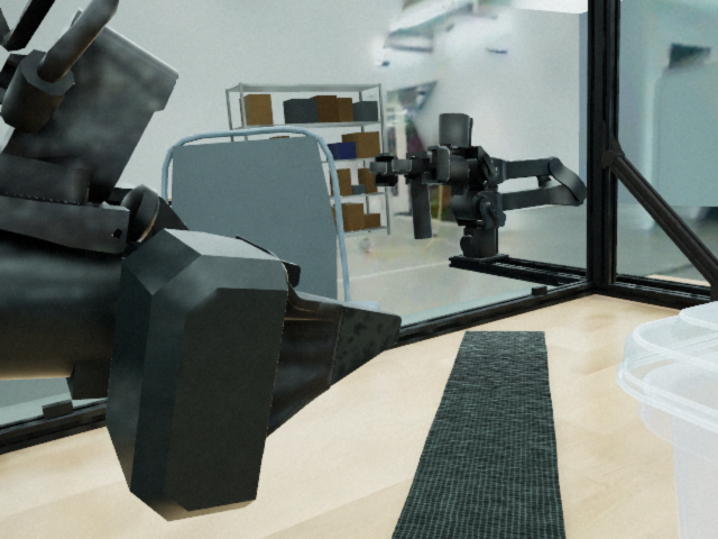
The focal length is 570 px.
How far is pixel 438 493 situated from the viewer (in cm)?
38.7

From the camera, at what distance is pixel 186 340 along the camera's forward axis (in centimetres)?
11.6

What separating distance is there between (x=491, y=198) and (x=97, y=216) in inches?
38.97

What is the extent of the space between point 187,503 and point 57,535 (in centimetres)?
32.0

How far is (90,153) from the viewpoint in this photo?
6.35 inches

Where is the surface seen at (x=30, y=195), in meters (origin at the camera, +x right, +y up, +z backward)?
(-0.090, 0.020, -0.156)

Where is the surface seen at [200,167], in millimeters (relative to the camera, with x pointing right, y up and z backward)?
(-397, 254, -1429)

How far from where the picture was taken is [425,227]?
40.62 inches

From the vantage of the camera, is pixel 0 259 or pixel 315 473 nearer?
pixel 0 259

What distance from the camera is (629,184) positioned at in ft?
2.630

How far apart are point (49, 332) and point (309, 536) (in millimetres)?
248

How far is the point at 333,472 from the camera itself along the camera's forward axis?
42.6 centimetres

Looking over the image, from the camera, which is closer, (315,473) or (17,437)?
(315,473)

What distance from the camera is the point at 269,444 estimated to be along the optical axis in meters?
0.476

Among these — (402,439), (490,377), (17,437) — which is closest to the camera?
(402,439)

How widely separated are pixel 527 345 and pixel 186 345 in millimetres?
602

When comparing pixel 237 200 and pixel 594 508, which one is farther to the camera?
pixel 237 200

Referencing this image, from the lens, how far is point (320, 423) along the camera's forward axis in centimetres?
50.7

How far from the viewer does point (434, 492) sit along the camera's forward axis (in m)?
0.389

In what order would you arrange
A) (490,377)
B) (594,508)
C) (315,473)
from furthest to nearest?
(490,377), (315,473), (594,508)

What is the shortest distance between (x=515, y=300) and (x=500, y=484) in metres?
0.436

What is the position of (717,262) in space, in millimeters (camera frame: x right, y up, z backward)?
(456, 9, -728)

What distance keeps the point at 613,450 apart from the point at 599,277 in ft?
1.599
